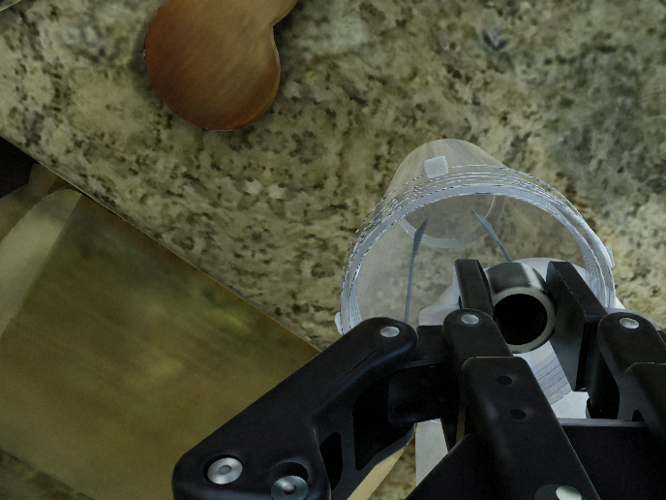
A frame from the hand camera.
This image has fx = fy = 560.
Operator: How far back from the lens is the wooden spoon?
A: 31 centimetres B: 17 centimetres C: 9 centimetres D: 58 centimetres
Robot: A
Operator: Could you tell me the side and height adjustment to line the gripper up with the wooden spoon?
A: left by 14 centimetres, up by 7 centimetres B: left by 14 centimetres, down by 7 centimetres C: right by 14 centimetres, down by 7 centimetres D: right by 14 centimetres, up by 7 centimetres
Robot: A
